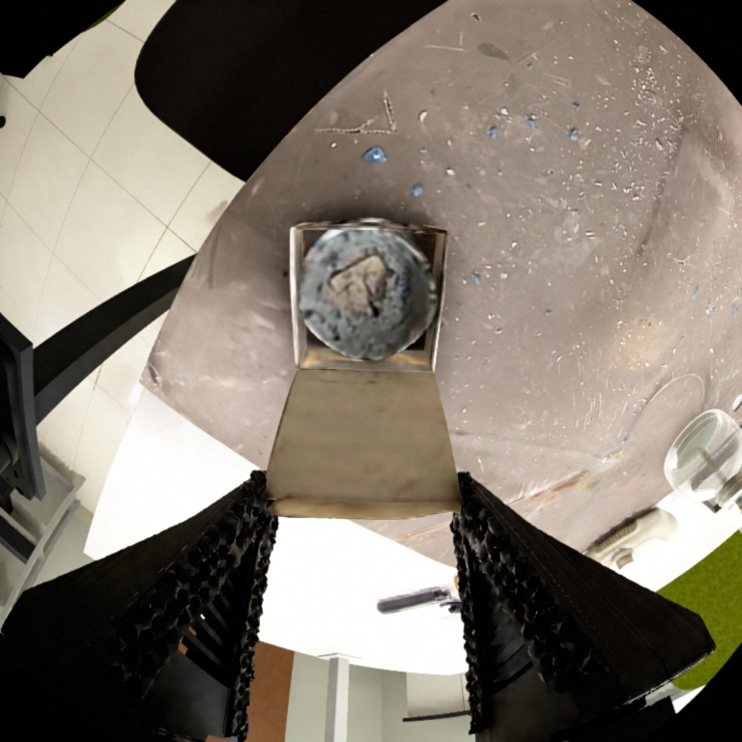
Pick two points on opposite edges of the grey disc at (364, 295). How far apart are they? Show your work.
Real size ≈ 5.0 cm
Opposite edges: (297, 295), (436, 295)
Size in the image = 436 - 297 = 139 px
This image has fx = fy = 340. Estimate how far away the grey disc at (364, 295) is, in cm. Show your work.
Depth = focal length · real size / size in the image = 340 · 5.0 / 139 = 12.2 cm
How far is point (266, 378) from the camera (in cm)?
15.3
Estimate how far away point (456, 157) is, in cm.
10.5
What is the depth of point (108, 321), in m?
0.293
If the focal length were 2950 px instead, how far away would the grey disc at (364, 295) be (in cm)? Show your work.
Depth = focal length · real size / size in the image = 2950 · 5.0 / 139 = 106.1 cm
